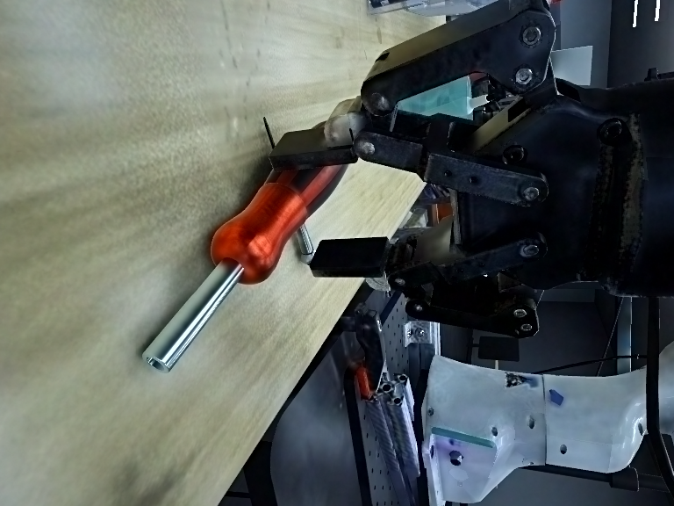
Operator: What's the camera's distance to pixel (650, 250)?
Robot: 12.7 centimeters
Operator: What's the camera's distance to pixel (554, 402)?
Robot: 52.3 centimeters
Operator: What's the camera's distance to pixel (520, 333)?
Robot: 20.0 centimeters
